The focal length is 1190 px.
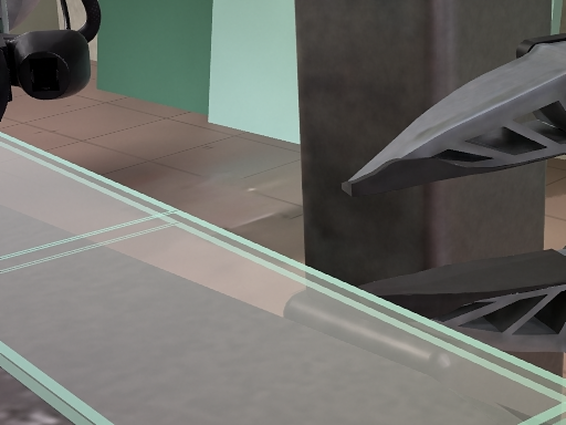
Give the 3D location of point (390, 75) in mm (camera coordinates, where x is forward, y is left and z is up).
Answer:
(570, -52, 65)

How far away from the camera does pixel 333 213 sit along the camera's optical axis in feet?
2.050

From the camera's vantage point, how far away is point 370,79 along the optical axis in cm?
58.0

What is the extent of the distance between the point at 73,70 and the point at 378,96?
0.148m

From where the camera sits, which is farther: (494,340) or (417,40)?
(417,40)

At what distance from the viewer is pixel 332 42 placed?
59.2 cm

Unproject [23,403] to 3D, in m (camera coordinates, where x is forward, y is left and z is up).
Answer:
(0.263, 0.057, -0.042)

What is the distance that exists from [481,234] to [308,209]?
0.095m

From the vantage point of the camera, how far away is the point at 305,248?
65.1cm

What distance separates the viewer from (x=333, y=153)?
61.3 cm

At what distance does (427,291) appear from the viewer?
32.1cm

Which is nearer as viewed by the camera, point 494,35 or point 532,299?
point 532,299

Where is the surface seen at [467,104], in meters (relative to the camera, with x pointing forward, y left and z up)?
(0.314, -0.049, 0.028)

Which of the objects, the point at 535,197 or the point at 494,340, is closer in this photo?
the point at 494,340

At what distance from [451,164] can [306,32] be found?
30.7 centimetres

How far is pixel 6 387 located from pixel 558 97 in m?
0.156

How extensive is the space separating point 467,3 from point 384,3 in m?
0.039

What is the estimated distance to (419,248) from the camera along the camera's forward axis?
0.587 meters

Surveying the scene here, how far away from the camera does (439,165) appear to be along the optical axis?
0.307m

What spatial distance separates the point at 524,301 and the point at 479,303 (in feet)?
0.047

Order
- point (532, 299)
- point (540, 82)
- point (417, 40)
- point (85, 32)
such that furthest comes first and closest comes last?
point (85, 32) → point (417, 40) → point (532, 299) → point (540, 82)

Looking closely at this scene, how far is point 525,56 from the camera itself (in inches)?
12.93

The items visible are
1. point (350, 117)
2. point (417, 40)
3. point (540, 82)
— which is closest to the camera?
point (540, 82)
